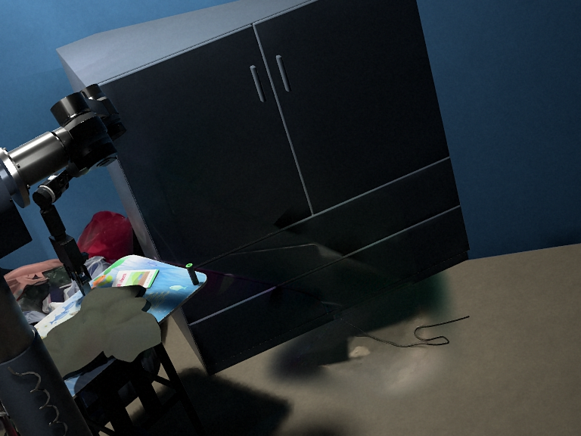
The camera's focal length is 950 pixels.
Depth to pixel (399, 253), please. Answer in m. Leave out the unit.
3.38
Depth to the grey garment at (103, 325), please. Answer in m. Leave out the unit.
2.68
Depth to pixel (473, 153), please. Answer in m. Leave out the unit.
3.27
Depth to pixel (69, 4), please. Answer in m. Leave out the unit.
3.15
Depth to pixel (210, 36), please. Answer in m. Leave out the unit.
2.85
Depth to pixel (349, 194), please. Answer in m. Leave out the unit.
3.20
